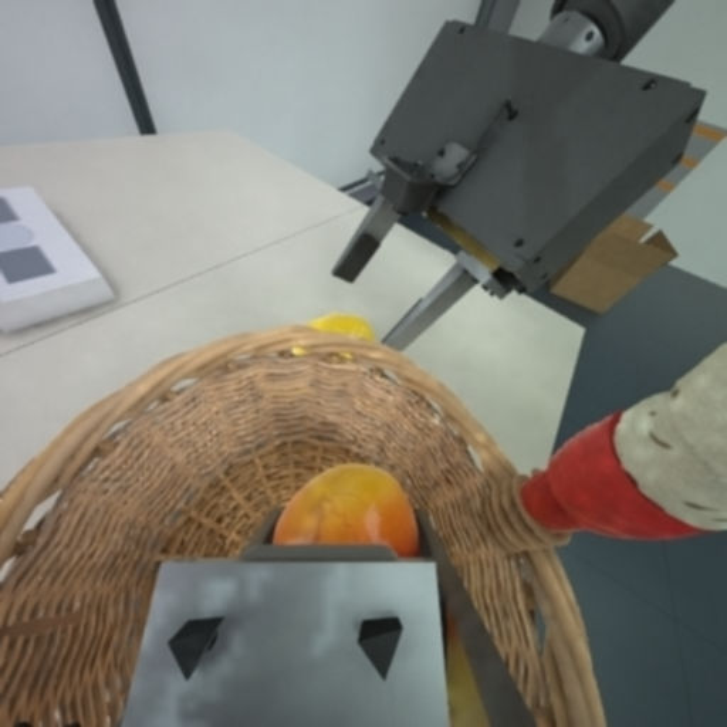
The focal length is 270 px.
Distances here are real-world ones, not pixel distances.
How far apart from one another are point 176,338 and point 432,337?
0.878 ft

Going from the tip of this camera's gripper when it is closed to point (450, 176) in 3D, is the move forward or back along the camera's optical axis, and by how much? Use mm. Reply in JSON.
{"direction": "forward", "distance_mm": 39}

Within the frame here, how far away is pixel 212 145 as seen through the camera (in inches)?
21.23

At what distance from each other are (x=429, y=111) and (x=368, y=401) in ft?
0.625

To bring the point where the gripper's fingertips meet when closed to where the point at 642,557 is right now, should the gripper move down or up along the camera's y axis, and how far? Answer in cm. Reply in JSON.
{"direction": "down", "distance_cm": 63.9}

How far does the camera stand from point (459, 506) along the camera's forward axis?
0.149 metres

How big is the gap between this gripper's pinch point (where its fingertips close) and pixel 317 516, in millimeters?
40

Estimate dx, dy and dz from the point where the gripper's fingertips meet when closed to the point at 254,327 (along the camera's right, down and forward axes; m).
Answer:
(-0.106, -0.112, 0.167)

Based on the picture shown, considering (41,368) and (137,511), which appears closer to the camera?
(137,511)

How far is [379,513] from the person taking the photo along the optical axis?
8.8 cm

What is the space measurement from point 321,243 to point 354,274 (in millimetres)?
188

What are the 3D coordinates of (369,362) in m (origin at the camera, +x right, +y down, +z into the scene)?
(0.003, 0.000, 0.141)

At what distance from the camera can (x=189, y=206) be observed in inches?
15.49

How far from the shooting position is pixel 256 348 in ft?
0.426

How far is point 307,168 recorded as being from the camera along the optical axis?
1.243 meters

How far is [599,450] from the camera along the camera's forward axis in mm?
63

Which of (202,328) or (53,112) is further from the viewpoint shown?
(53,112)

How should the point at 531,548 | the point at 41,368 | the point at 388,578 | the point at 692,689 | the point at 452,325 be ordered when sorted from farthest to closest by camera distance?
the point at 692,689
the point at 452,325
the point at 41,368
the point at 531,548
the point at 388,578

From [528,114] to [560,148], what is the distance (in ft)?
0.092

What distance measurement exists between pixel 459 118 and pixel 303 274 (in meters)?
0.234

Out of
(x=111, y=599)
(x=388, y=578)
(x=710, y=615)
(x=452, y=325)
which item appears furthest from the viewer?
(x=710, y=615)

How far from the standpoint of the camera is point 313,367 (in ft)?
0.517

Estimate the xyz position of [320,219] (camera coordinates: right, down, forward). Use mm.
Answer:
(-71, -236, 445)

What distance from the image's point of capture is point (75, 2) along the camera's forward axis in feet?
1.685

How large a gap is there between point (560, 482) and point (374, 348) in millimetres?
90

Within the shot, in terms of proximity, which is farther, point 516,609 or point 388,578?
point 516,609

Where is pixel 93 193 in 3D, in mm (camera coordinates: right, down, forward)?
(-364, -229, 367)
